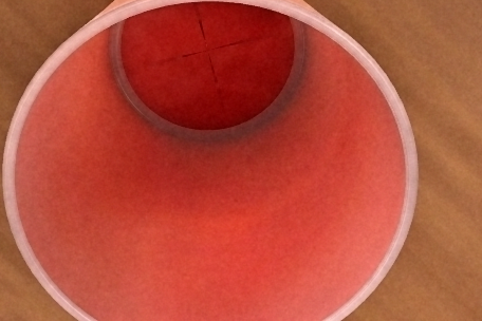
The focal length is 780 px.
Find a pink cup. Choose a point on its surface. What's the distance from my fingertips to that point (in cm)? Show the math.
Where the fingertips would meet: at (208, 246), depth ≈ 7.2 cm
Pink cup: at (267, 113), depth ≈ 13.1 cm
Ahead = object depth − fingertip depth = 13.1 − 7.2 = 5.9 cm
Right of the fingertips ≈ 1.1 cm
Down from the fingertips ≈ -1.2 cm
Straight-line distance = √(ahead² + right² + down²) = √(5.9² + 1.1² + (-1.2)²) = 6.1 cm
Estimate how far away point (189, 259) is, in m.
0.103
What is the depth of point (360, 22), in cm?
12.5
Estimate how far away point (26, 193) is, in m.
0.086
